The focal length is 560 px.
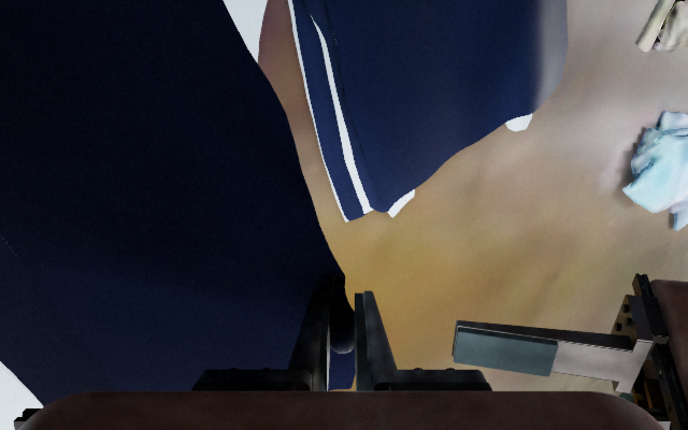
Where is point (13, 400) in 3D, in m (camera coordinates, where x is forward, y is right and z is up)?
(0.516, -0.306, -0.172)

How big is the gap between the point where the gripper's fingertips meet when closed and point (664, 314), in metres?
0.14

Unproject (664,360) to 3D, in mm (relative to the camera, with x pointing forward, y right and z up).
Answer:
(228, 131, -60)

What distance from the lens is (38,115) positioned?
17.6cm

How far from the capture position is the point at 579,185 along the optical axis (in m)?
1.03

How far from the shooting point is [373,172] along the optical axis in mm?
670

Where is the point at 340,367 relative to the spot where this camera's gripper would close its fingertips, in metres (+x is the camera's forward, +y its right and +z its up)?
(0.019, -0.001, -0.023)

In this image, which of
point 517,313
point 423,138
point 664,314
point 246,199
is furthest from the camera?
point 517,313

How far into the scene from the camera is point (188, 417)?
4.29 inches

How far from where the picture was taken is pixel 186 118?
17.2cm

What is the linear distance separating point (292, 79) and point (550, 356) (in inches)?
15.30

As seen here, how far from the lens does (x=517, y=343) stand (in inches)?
9.55

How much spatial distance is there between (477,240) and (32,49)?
810mm

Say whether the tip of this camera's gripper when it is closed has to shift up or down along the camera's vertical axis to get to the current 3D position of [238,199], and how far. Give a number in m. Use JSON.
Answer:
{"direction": "up", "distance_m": 0.045}

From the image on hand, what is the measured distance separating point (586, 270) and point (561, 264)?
13.5cm

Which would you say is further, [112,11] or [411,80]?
[411,80]

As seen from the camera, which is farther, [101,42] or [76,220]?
[76,220]

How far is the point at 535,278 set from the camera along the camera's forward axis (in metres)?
1.11

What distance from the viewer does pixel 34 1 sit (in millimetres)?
155

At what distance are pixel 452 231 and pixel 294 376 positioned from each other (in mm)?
739

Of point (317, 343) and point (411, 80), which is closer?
point (317, 343)

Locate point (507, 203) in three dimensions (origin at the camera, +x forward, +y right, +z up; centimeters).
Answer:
(90.7, 26.7, 1.8)

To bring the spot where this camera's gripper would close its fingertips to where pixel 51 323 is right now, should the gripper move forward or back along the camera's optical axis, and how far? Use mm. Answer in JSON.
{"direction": "forward", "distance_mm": 161}

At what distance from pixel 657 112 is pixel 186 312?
1.11 metres

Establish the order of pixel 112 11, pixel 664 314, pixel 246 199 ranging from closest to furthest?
pixel 112 11 → pixel 246 199 → pixel 664 314

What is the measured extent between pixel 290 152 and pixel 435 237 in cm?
67.6

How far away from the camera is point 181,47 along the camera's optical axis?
0.522 feet
